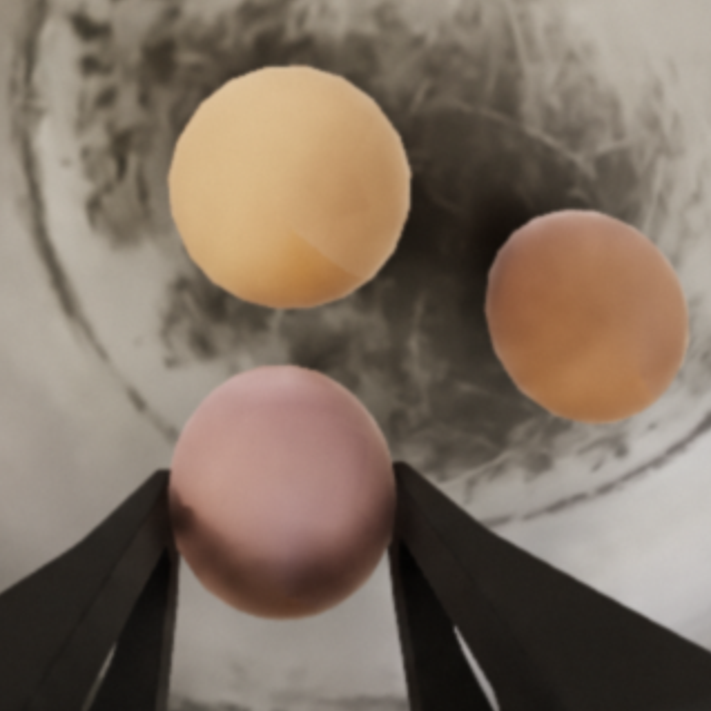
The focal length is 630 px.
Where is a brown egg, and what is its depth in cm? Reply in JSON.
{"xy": [279, 540], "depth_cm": 8.9}
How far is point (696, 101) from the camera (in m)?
0.12
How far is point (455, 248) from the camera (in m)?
0.14
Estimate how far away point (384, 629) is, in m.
0.18
